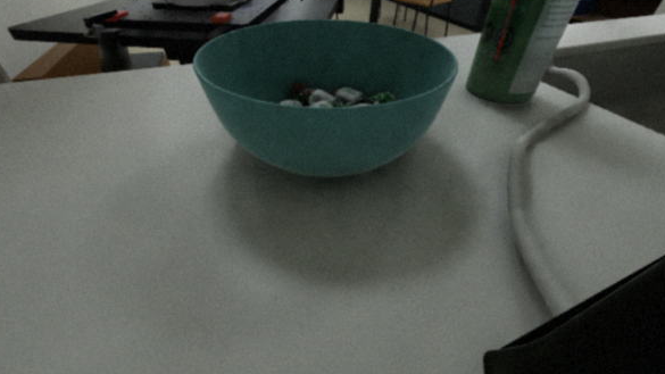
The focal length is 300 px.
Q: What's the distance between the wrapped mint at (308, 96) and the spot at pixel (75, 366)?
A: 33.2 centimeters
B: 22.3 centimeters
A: B
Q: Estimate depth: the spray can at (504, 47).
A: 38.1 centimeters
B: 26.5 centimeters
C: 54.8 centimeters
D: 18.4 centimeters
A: B
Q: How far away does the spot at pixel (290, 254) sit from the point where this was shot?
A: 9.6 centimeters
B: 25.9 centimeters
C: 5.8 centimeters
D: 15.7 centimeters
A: D
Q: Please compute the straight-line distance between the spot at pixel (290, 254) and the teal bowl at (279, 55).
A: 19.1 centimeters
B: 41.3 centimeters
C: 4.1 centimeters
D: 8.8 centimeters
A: A
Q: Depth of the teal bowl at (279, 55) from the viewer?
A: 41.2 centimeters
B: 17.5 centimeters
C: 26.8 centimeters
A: C
